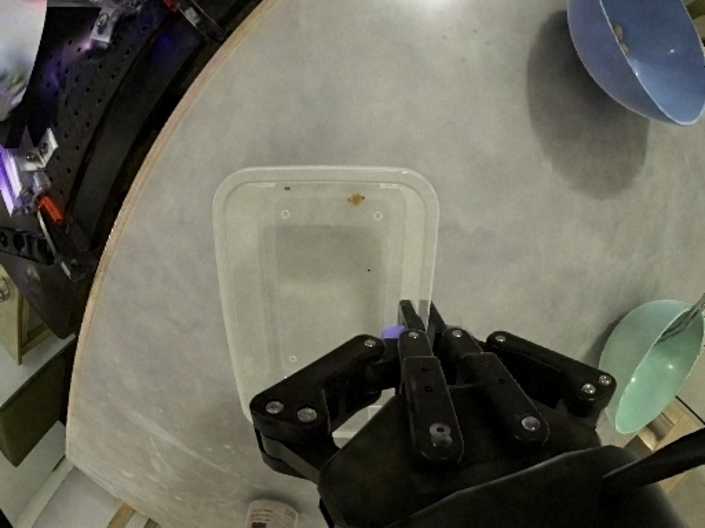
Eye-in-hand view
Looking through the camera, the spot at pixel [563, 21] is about 16 cm away.
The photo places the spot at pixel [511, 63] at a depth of 18 cm.
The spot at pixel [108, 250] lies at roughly 22 cm from the camera.
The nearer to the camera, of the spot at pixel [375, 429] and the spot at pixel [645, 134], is the spot at pixel [375, 429].
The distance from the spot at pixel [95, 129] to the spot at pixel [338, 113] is 22 cm.
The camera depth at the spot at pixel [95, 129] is 19 cm.
